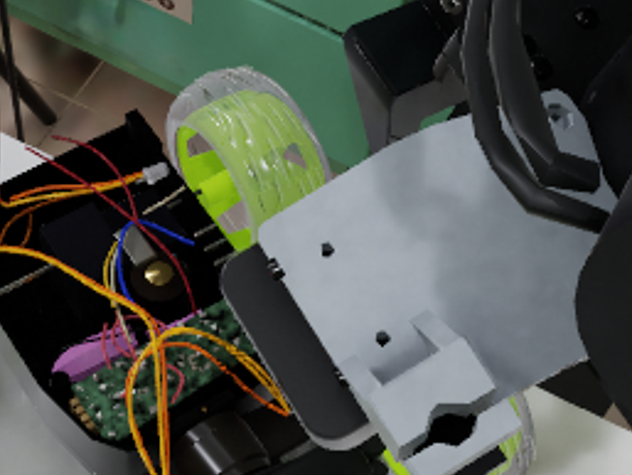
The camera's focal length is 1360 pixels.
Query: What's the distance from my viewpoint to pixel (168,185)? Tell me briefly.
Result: 44.9 cm or so.
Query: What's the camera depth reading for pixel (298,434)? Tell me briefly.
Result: The camera is 40.8 cm from pixel (298,434).
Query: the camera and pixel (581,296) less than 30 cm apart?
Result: yes
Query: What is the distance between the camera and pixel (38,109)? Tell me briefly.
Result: Roughly 163.8 cm.
